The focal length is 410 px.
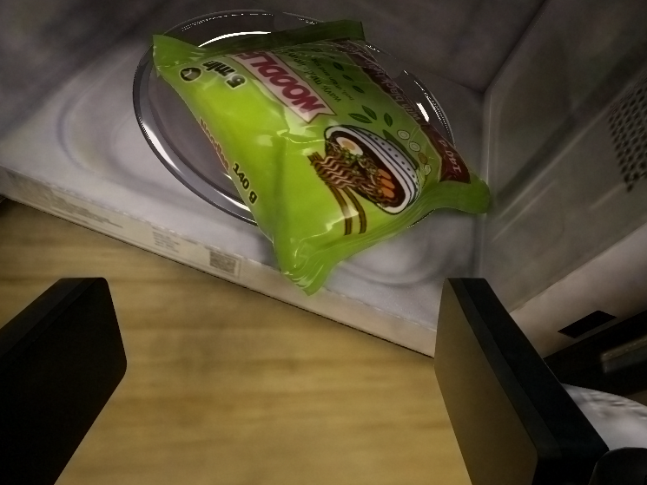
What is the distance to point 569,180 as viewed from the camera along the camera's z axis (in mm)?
184

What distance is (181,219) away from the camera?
222 millimetres

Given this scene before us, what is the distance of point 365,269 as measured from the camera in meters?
0.249

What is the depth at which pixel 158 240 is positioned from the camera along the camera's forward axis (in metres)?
0.232

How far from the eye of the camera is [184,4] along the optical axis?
333 millimetres

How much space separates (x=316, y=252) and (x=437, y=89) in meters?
0.242

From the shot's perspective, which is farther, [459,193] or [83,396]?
[459,193]

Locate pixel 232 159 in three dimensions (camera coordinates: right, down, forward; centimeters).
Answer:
(-4.9, -4.5, 22.0)

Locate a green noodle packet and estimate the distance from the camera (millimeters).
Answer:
[270,98], 219 millimeters

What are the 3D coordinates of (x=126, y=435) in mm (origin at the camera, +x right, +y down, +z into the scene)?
(-100, 98, 207)

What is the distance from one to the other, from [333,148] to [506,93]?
0.543 feet

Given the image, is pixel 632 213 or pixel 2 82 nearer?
pixel 632 213

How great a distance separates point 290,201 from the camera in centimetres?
19.8

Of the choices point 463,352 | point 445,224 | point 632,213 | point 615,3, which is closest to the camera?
point 463,352

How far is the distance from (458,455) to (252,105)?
232 millimetres

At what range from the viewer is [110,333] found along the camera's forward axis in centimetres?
7.6

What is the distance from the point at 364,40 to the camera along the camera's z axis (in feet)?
0.991

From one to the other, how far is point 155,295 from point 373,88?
0.187m
